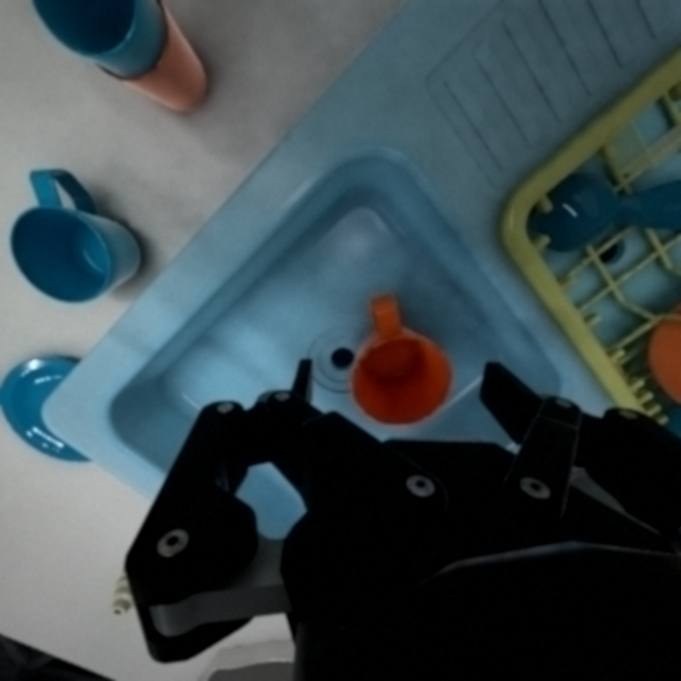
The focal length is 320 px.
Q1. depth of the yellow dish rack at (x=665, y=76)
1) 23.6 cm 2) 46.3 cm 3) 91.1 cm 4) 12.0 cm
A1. 4

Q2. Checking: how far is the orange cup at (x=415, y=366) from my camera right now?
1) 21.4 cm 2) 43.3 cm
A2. 1

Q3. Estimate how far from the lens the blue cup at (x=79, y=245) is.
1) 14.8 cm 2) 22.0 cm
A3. 2

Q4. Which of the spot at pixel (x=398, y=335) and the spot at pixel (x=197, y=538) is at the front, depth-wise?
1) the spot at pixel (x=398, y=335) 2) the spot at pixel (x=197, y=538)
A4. 2

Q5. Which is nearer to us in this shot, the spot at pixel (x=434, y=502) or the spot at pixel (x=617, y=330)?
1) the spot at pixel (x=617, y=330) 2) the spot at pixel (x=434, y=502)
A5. 2

